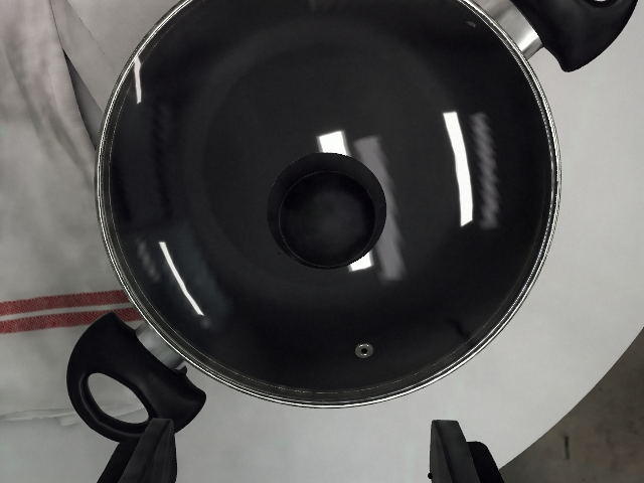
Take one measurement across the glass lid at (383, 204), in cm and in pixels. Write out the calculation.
True size ≈ 24.2 cm
Edge pixels: (95, 204), (559, 204)
Size in the image = 559 - 95 = 464 px
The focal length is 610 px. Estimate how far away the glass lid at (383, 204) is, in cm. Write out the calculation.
Distance from the camera = focal length × true size / size in the image = 610 × 24.2 / 464 = 31.8 cm
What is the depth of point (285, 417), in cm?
48.0
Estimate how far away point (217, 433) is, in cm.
48.4
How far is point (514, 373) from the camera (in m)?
0.47
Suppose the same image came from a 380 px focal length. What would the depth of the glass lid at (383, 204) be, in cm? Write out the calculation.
Distance from the camera = focal length × true size / size in the image = 380 × 24.2 / 464 = 19.8 cm
